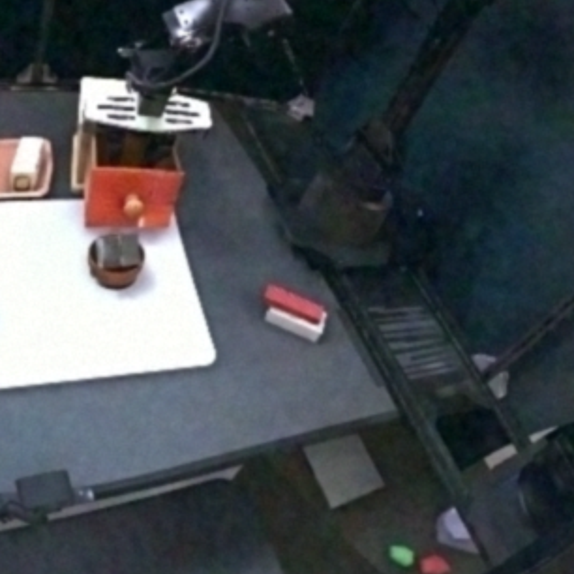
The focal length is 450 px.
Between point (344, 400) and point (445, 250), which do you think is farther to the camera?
point (445, 250)

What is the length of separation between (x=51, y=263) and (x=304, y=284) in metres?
0.339

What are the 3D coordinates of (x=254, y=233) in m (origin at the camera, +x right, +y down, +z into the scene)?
(-0.049, -0.080, 0.667)

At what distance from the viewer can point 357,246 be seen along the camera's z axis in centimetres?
68.8

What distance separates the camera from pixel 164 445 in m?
0.402

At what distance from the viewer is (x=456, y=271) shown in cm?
75.5

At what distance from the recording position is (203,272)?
575mm

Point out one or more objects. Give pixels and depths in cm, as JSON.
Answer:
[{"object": "white cutting board", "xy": [23, 241], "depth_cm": 48.9}]

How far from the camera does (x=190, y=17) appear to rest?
370mm

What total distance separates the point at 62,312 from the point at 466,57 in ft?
2.432

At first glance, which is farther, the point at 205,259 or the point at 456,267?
the point at 456,267

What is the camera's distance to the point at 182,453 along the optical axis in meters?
0.404

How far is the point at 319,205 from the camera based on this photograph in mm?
649

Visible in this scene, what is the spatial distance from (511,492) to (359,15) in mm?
943

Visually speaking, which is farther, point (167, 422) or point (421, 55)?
point (421, 55)

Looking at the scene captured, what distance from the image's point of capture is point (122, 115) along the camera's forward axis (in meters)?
0.459

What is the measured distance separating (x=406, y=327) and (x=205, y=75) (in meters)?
0.665

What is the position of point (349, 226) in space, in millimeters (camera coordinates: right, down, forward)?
(90, -89, 646)
